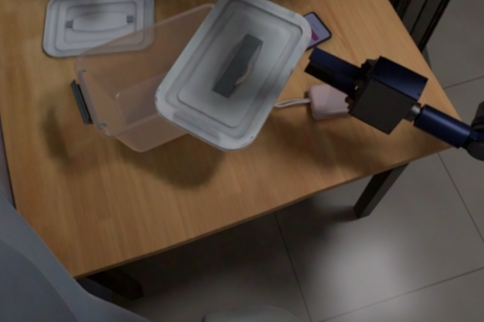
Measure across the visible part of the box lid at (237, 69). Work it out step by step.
Actual size ≈ 19.6 cm
Opposite edges: (188, 42), (280, 94)
Apparent size = √((280 - 188)² + (94 - 42)²) = 106 px
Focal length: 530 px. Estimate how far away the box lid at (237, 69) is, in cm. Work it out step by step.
Depth = focal length × actual size / apparent size = 530 × 19.6 / 106 = 98.0 cm
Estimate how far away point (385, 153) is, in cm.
105.2
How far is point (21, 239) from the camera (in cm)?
65.1
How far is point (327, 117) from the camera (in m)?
1.083
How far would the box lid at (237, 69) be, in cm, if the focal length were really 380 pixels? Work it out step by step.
Depth = focal length × actual size / apparent size = 380 × 19.6 / 106 = 70.3 cm
